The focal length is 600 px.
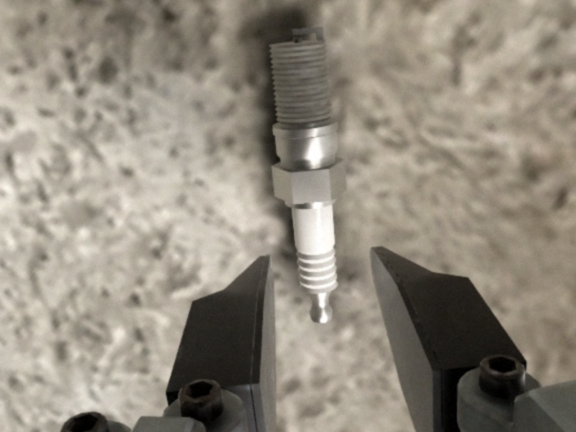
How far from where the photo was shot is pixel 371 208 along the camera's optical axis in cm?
16.3

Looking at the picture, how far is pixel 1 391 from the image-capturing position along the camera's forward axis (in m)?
0.180

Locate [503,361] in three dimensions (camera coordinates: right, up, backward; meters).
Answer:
(0.026, -0.017, -0.071)

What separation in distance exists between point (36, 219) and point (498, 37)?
0.424 feet

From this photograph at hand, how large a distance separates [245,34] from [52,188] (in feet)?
0.214

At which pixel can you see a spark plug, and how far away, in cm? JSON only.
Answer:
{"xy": [308, 192], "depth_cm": 14.4}

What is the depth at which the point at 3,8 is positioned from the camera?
5.70 inches

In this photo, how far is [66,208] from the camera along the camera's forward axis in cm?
16.1

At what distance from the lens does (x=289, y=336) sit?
175 mm

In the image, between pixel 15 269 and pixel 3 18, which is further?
pixel 15 269

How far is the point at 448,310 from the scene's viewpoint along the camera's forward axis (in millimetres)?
92

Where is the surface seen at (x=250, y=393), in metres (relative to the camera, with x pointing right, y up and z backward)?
(-0.005, -0.023, -0.079)

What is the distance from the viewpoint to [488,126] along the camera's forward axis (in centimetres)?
15.6

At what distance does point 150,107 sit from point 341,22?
5.2cm

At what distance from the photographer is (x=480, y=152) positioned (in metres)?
0.158

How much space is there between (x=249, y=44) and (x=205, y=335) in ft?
0.273
